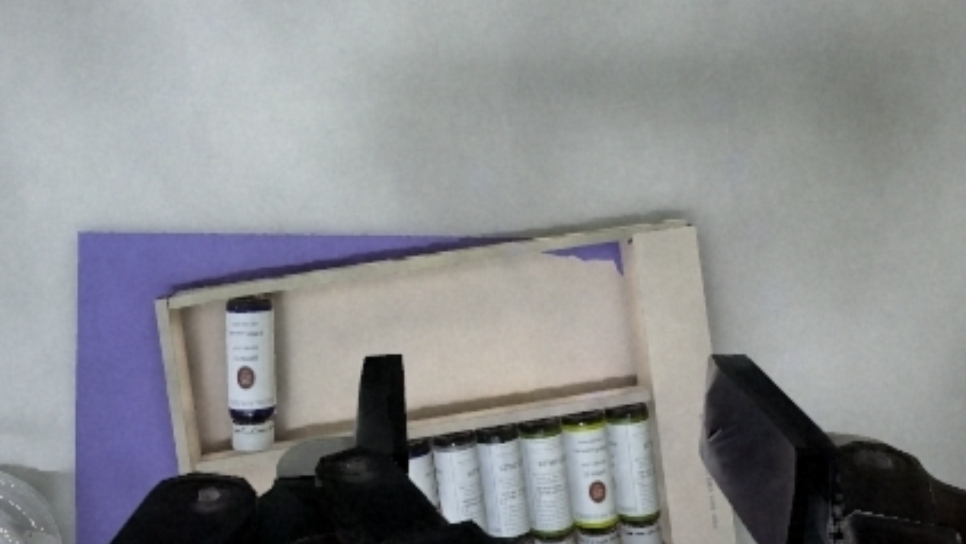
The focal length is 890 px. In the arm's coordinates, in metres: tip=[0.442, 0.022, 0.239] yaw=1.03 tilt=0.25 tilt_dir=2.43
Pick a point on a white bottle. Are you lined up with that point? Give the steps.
White bottle: pixel (259, 408)
Going straight down, the gripper lands at: (409, 274)
Offset right in the image ≈ -0.079 m
Offset up in the image ≈ -0.066 m
Image right, in the arm's axes = (cos(yaw), sin(yaw)) = (cos(1.03), sin(1.03)) = (0.515, 0.857)
Image up, in the arm's axes = (-sin(yaw), cos(yaw)) = (-0.857, 0.515)
Move = offset right * image right + offset up * image up = -0.079 * (0.515, 0.857) + (-0.066) * (-0.857, 0.515) = (0.016, -0.102) m
Goal = tip + move = (0.442, 0.022) + (0.016, -0.102) = (0.458, -0.080) m
Length of the move = sqrt(0.016^2 + (-0.102)^2) = 0.103 m
Lined up (within 0.02 m)? 0.103 >= 0.02, so no
